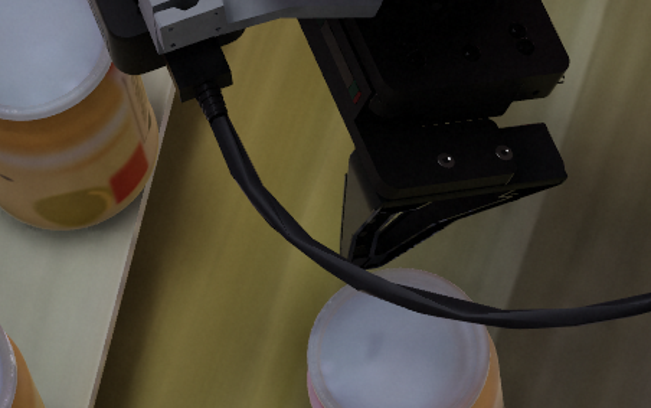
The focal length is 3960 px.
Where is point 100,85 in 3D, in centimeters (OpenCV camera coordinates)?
(-7.4, -3.9, 129.7)

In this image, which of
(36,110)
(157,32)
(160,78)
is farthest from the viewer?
(160,78)

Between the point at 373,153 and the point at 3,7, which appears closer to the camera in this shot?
the point at 373,153

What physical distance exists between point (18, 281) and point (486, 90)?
0.26 metres

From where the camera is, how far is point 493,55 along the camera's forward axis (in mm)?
1169

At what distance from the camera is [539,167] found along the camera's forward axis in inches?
46.69

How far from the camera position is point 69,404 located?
52.86 inches

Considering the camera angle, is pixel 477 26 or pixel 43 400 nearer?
pixel 477 26

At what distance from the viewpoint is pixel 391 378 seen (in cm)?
129.0

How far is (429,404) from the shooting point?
1.28m

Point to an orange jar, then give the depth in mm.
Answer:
[84,157], 1318 mm

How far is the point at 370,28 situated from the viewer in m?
1.16

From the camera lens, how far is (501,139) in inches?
46.40

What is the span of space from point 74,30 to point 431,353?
0.16 meters

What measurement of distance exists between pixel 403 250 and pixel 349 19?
102 mm

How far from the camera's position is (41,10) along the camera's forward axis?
1.30 metres

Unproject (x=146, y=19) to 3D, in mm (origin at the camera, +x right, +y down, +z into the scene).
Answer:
(-52, -53, 1139)

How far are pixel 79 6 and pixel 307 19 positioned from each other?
0.14m
